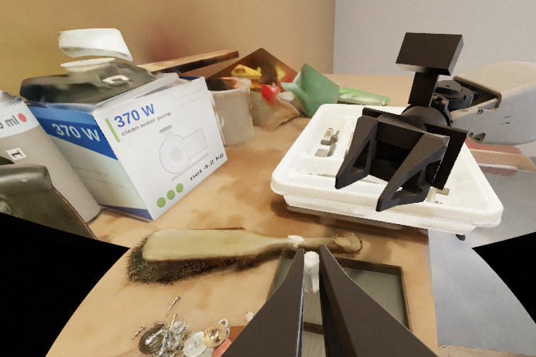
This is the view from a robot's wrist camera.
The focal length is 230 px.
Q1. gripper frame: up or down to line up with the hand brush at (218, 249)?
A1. down

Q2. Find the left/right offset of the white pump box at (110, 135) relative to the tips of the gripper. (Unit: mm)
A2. left 255 mm

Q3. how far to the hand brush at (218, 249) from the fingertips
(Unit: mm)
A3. 198 mm

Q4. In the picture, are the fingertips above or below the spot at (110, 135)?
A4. below

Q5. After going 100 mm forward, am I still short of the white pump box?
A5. yes

